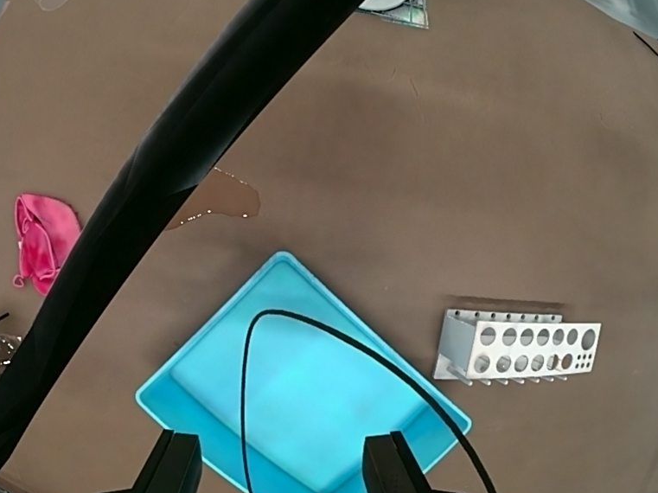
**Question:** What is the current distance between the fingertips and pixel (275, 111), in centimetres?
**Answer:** 41.7 cm

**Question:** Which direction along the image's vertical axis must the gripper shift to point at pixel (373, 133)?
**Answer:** up

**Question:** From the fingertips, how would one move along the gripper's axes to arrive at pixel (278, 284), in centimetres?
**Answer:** left: 0.5 cm; up: 0.6 cm; forward: 32.1 cm

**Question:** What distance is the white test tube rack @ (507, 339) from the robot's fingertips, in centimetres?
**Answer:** 42.9 cm

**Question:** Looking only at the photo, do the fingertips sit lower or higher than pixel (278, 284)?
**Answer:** lower

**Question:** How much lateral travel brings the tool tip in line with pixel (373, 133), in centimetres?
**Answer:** right: 12.3 cm

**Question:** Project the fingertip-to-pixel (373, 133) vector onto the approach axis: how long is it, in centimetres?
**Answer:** 34.4 cm

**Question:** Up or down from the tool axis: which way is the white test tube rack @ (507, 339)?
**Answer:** down

